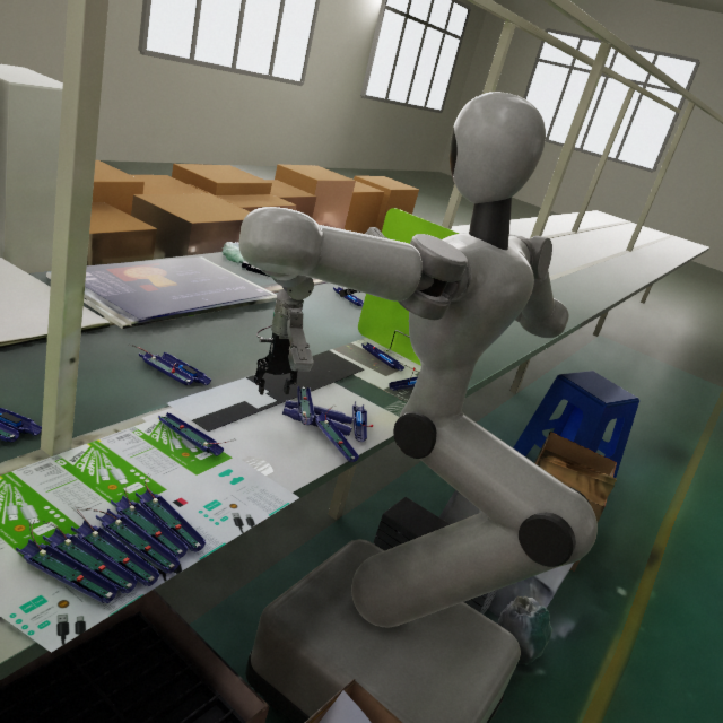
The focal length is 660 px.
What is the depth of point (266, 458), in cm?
139.2
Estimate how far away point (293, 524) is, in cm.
237.6
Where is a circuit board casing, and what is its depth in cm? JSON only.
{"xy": [175, 375], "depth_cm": 158.5}
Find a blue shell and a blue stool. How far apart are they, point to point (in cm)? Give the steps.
Blue shell: at (168, 512), depth ≈ 115.2 cm
Blue stool: at (585, 393), depth ≈ 297.6 cm
Gap in the image plane ≈ 134.6 cm
Depth gap = 297.6 − 115.2 = 182.4 cm
Straight-line distance = √(gap in the image plane² + depth gap²) = √(134.6² + 182.4²) = 226.7 cm
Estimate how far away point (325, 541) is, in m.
2.339
